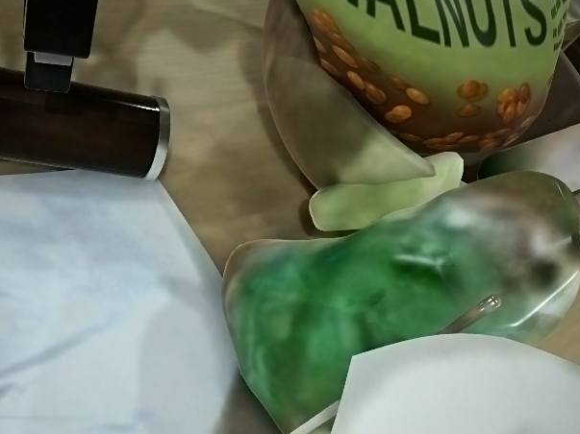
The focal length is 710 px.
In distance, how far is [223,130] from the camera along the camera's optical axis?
548 millimetres

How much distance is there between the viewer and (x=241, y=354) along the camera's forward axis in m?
0.425

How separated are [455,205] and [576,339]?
0.926 ft

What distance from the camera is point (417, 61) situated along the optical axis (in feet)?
1.163

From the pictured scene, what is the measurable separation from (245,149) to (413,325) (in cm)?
22.6

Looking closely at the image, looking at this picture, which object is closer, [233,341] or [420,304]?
[420,304]

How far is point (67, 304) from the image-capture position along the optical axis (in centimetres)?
40.1

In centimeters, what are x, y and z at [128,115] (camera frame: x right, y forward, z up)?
(-9.9, 43.4, 6.2)

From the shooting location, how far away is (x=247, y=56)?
2.013ft

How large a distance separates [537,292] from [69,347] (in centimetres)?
25.1

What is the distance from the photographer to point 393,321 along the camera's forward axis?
381mm

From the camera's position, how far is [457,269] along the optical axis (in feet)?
1.233

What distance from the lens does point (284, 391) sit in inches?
15.85

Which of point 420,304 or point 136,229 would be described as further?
point 136,229

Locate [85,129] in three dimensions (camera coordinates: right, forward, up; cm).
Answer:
(-12.2, 42.1, 5.3)

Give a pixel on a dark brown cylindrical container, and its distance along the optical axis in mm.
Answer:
[117,132], 430 mm

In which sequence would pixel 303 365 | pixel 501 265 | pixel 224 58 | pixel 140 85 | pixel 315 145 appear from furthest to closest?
pixel 224 58 > pixel 140 85 > pixel 315 145 > pixel 303 365 > pixel 501 265

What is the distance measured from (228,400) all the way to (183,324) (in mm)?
54
